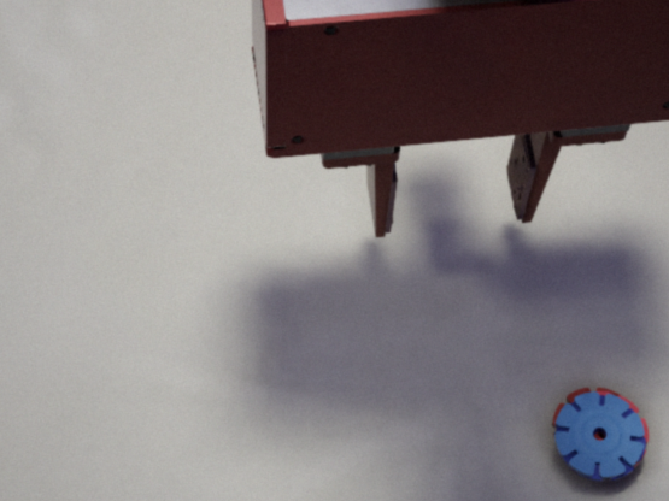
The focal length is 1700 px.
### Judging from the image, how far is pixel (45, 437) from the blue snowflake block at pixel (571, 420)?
Somewhere around 193 millimetres.

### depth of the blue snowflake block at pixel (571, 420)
It's roughly 620 millimetres from the lens.

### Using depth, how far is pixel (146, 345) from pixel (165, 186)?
Just about 68 millimetres.

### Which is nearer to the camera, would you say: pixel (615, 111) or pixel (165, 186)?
Should be pixel (615, 111).

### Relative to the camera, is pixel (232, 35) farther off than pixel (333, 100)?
yes

